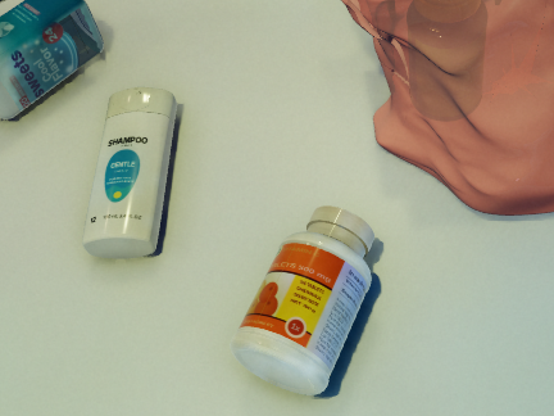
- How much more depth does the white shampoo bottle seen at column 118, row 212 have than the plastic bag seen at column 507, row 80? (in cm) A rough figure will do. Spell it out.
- Eight centimetres.
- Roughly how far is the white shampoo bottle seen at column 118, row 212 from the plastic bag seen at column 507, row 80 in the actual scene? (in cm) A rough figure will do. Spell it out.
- Twenty-five centimetres.
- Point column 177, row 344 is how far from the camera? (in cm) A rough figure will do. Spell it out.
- Fifty centimetres.
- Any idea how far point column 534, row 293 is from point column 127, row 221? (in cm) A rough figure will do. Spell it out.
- Twenty-five centimetres.
